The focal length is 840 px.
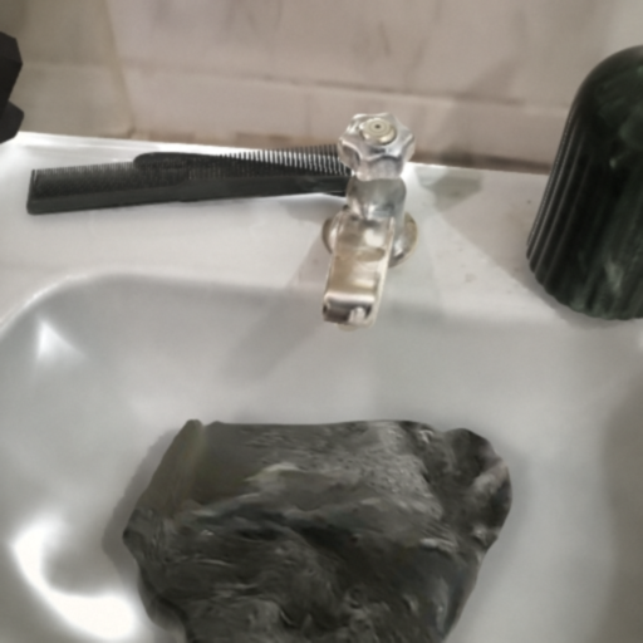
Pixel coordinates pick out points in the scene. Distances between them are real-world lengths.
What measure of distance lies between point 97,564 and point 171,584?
0.180 feet

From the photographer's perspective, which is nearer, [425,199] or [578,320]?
[578,320]

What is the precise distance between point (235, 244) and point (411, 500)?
16.1 centimetres

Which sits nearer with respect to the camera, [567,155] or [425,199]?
[567,155]

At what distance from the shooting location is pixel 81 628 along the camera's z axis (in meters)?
0.41

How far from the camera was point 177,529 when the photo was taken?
43.1 cm

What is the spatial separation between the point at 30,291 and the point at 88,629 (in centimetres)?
16.8

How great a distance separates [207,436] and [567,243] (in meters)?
0.22

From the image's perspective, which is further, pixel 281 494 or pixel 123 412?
pixel 123 412

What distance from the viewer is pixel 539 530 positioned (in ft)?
1.51

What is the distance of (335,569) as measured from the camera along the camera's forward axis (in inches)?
15.86

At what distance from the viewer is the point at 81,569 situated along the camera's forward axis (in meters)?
0.43

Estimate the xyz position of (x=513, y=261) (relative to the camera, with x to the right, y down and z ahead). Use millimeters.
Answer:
(97, -30, 426)

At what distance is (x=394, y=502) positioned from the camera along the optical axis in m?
0.43

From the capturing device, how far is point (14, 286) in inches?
16.42

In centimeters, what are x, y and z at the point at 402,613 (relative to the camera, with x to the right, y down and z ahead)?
(3.9, 14.0, 40.1)

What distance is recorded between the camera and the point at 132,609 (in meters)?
0.43
